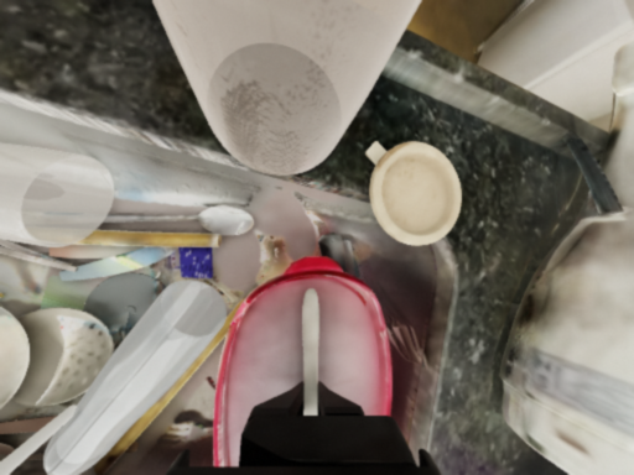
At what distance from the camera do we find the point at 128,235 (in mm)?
204

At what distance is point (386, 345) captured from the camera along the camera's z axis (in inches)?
7.37

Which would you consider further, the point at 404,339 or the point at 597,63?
the point at 597,63

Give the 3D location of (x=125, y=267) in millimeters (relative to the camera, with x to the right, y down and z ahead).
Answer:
(-206, 33, 213)

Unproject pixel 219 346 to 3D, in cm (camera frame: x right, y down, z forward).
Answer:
(-11.6, 13.1, 23.6)

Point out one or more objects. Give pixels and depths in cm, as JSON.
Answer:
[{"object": "wooden handle", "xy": [167, 238], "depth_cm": 21.1}, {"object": "white utensil", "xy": [312, 379], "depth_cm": 15.3}, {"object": "blue sachet", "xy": [195, 256], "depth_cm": 22.7}, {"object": "round beige disc", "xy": [400, 179], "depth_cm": 15.1}, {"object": "clear drinking glass", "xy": [62, 204], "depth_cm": 20.1}, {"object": "dark grey strip", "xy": [590, 163], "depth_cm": 16.0}]

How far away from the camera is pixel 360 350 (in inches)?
7.41

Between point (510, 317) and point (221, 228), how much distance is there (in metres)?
0.30

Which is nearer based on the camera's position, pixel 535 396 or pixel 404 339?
pixel 535 396

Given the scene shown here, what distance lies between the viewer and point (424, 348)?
7.18 inches

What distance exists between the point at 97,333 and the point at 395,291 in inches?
12.68

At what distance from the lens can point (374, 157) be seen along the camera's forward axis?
0.14 meters

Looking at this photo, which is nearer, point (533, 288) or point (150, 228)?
point (533, 288)

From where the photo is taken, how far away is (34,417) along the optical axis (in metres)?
0.20

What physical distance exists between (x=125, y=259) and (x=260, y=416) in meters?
0.22

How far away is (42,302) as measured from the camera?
0.657 feet

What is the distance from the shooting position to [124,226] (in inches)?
8.51

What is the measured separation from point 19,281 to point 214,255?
0.18m
